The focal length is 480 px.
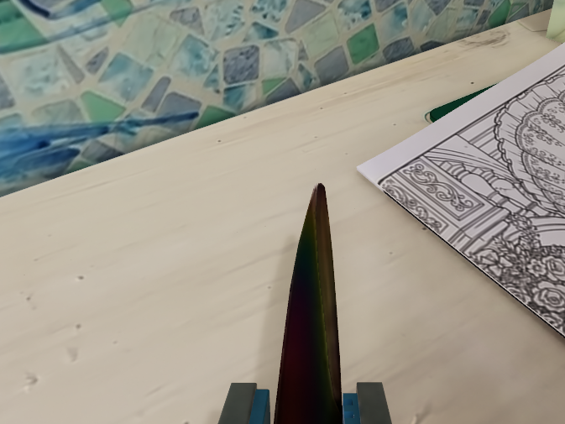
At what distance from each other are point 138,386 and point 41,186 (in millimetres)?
116

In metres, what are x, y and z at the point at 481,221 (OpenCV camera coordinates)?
(0.086, 0.004, 0.202)

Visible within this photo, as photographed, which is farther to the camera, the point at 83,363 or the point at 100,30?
the point at 100,30

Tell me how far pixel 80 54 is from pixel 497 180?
19.9cm

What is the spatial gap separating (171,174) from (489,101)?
0.173m

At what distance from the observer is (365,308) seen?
0.182 m

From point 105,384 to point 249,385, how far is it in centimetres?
8.0

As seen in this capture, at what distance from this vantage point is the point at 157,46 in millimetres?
233

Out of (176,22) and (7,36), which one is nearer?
(7,36)

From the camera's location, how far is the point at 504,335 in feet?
0.562

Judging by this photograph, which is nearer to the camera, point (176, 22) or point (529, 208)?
point (529, 208)

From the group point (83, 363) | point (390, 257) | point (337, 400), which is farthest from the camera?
point (390, 257)

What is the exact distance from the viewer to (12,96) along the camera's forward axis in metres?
0.220

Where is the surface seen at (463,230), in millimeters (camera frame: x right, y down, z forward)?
(77, 8, 200)

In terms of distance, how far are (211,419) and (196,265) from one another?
0.061 metres

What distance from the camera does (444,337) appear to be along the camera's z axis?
172 millimetres

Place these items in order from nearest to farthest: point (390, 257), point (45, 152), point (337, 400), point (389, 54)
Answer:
point (337, 400)
point (390, 257)
point (45, 152)
point (389, 54)

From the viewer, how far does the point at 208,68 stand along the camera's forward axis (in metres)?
0.253

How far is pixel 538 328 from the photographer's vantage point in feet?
0.565

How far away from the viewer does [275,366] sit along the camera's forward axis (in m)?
0.169

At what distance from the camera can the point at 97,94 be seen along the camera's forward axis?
0.236 m

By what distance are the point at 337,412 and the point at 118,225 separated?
138mm

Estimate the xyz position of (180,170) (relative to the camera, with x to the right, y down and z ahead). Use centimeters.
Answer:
(-4.9, -2.0, 23.7)
